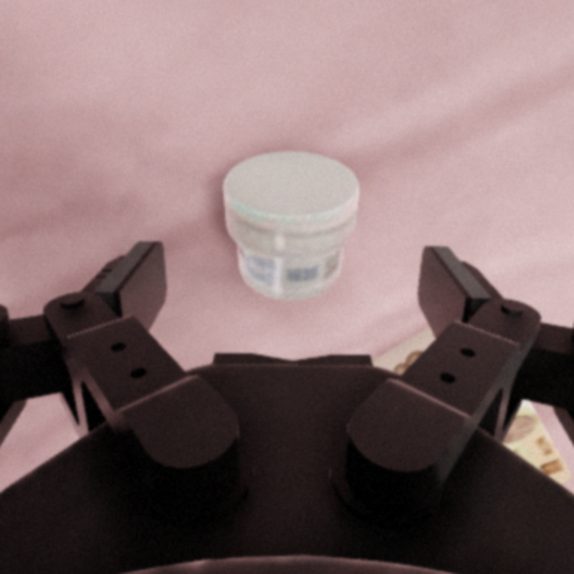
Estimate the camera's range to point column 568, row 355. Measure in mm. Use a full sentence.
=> Point column 568, row 355 appears at a camera distance of 97 mm.
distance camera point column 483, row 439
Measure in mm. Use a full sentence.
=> Point column 483, row 439 has a depth from the camera of 71 mm.
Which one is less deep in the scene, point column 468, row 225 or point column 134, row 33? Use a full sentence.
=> Of point column 468, row 225 and point column 134, row 33, the one in front from the camera's view is point column 134, row 33.
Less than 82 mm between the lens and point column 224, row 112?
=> Nope.
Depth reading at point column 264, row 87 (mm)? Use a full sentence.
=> The camera is separated from point column 264, row 87 by 178 mm.
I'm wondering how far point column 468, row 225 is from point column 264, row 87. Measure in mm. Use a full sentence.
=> The 3D distance between point column 264, row 87 and point column 468, row 225 comes to 138 mm.
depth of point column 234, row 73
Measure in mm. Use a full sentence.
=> The picture puts point column 234, row 73 at a depth of 172 mm.
